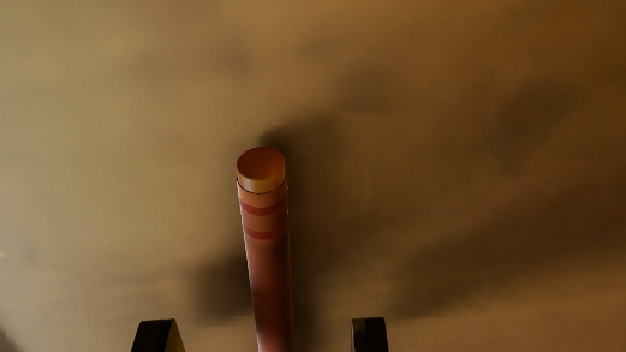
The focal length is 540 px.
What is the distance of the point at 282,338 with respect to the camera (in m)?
0.11

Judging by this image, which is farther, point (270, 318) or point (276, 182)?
point (270, 318)

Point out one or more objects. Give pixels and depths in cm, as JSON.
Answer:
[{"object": "red thin stick", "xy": [266, 285], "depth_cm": 10.0}]

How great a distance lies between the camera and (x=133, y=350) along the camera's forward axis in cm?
10.3

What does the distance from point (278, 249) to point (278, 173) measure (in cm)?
1.7

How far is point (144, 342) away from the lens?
104 millimetres

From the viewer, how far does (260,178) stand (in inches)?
3.20

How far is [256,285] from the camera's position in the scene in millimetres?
101

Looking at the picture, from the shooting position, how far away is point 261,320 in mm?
109

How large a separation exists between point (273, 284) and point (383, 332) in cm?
2.4

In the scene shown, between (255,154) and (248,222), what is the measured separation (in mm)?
12

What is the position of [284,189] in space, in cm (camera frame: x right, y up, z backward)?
(-0.5, -0.2, -8.6)

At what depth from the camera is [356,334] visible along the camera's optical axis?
0.348 ft

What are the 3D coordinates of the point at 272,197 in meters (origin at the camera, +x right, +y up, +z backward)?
(-0.006, -0.003, -0.084)

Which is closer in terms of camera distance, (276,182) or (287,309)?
(276,182)

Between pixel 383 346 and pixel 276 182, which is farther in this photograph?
pixel 383 346

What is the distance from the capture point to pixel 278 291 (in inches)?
4.02
